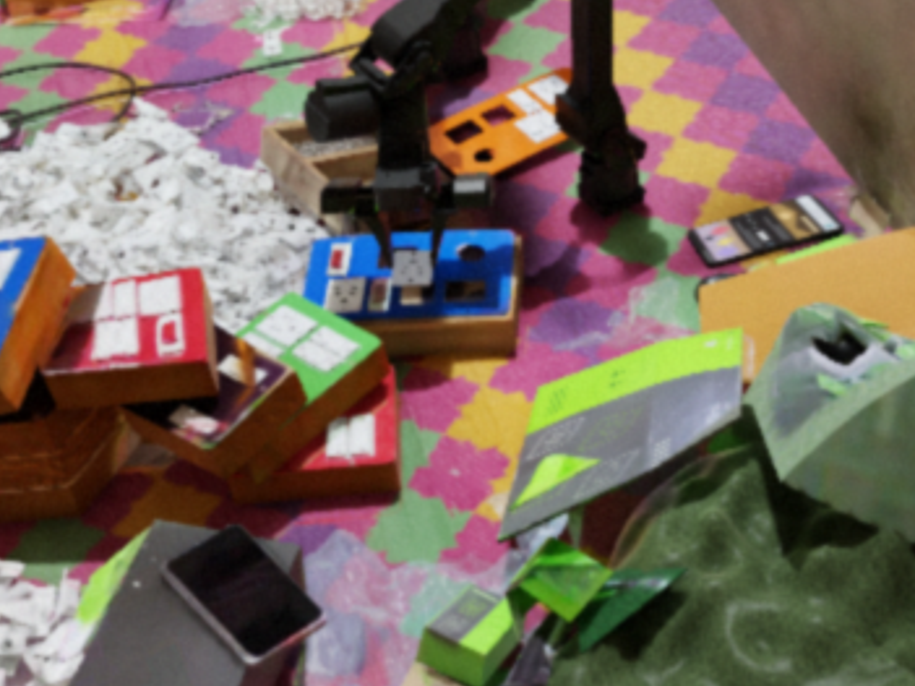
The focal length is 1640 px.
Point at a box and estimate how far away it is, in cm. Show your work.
Location: (165, 356)
Edge pixels: (47, 345), (213, 330)
Apparent size = sqrt((213 - 47)^2 + (345 - 330)^2) = 167 px
Actual size ≈ 16.3 cm
Distance = focal length * actual size / apparent size = 1640 * 16.3 / 167 = 160.1 cm
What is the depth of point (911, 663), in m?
1.403
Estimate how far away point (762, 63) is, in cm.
224.4
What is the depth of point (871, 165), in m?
1.964
